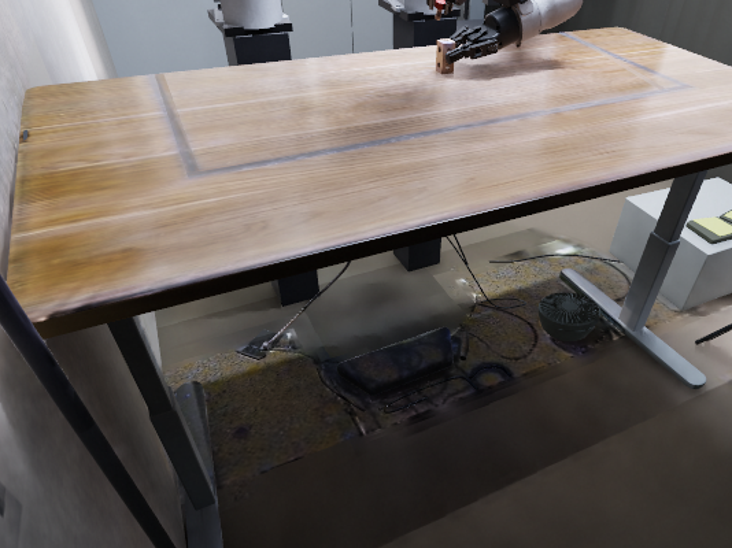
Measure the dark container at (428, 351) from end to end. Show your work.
Physical size ≈ 35.0 cm
Opposite edges: (348, 382), (452, 346)
Size in the image = sqrt((452 - 348)^2 + (382 - 346)^2) = 110 px
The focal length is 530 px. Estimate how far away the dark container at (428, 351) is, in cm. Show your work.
Depth = focal length * physical size / size in the image = 530 * 35.0 / 110 = 168.6 cm
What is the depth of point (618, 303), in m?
1.987
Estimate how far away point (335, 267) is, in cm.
208.5
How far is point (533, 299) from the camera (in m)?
1.986
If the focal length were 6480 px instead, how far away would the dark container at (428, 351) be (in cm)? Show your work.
Depth = focal length * physical size / size in the image = 6480 * 35.0 / 110 = 2061.8 cm
